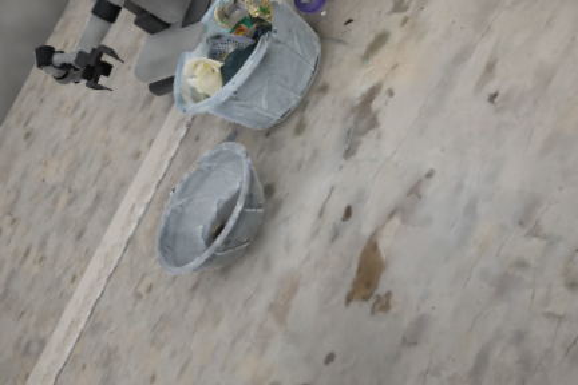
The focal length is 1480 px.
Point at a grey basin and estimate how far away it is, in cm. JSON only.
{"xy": [222, 225], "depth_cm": 464.4}
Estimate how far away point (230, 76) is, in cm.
452.9
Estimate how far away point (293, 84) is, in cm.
459.5
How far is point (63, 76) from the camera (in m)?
4.772
